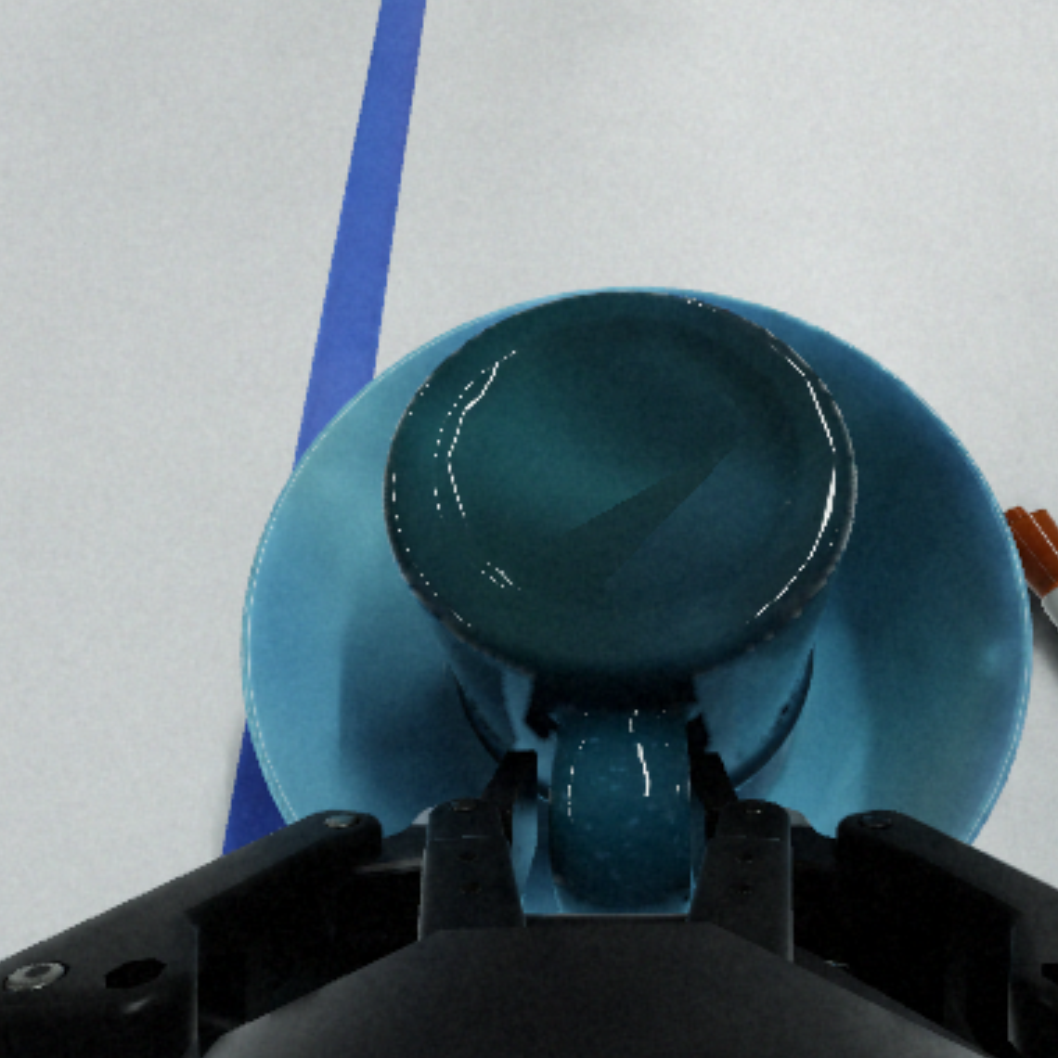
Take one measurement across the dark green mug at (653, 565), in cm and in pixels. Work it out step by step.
Real size ≈ 12.8 cm
Edge pixels: (534, 306), (751, 778)
Size in the image = √((751 − 534)² + (778 − 306)²) = 519 px
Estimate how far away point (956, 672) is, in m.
0.190
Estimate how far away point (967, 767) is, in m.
0.170
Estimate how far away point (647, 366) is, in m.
0.175
